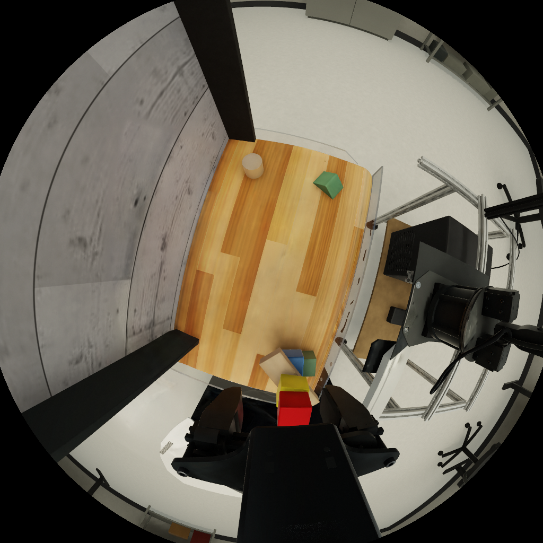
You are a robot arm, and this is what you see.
[request] I want to know how far the natural wood cylinder at pixel (x=254, y=165) is from the camera.
[reply] 245 millimeters, roughly.
[request] Depth of the natural wood plank at pixel (x=272, y=365) from the viewer?
[reply] 207 millimeters.
[request] Which is further into the scene, the yellow block at pixel (x=292, y=385) or the blue rectangular block at pixel (x=294, y=354)?
[reply] The blue rectangular block lies farther out.
[request] Looking at this photo, what's the depth of the green triangular block at pixel (x=334, y=186)?
[reply] Approximately 260 millimeters.
